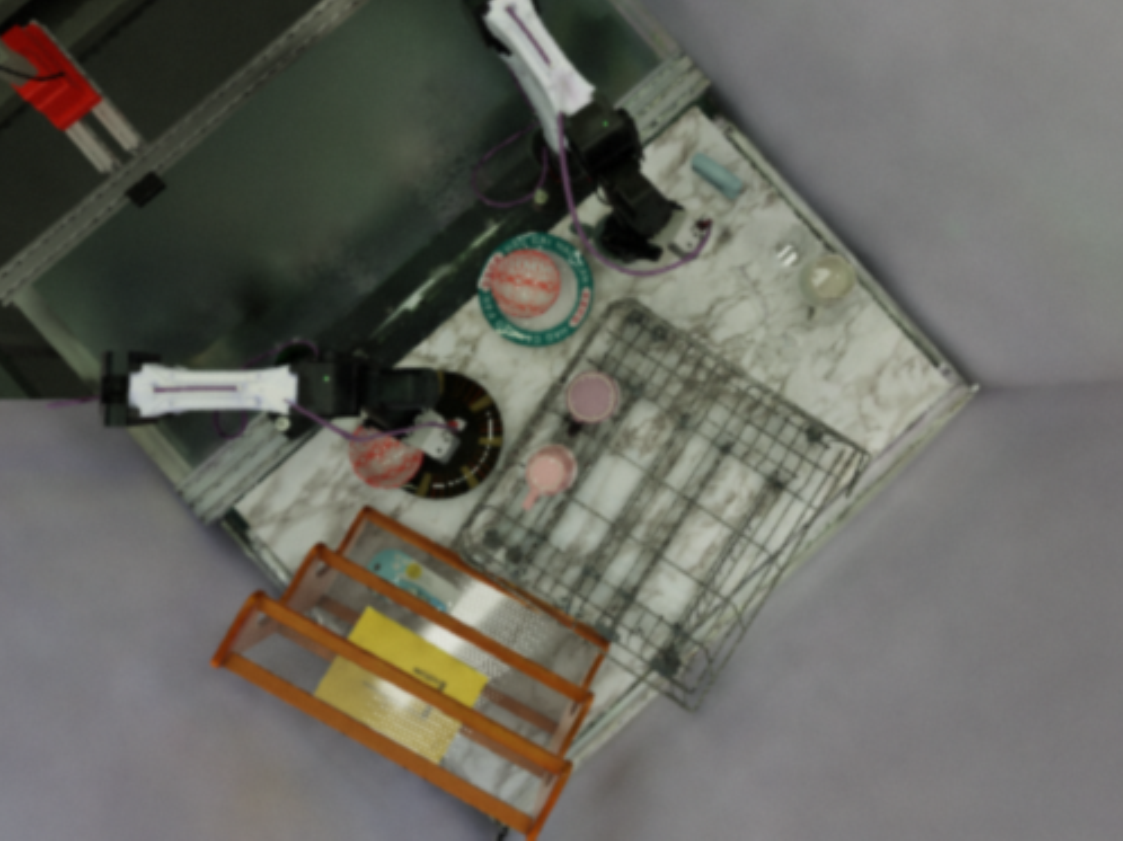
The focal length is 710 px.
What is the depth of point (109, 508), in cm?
109.9
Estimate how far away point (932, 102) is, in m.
0.852
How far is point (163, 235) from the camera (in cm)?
127.5
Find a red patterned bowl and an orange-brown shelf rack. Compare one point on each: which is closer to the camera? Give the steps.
Red patterned bowl: at (515, 278), depth ≈ 126.4 cm
Orange-brown shelf rack: at (519, 711), depth ≈ 109.3 cm
Depths: 109.3 < 126.4
Closer: orange-brown shelf rack
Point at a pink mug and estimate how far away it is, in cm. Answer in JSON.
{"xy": [542, 467], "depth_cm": 112.3}
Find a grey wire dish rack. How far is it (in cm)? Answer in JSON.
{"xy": [492, 535], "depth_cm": 122.6}
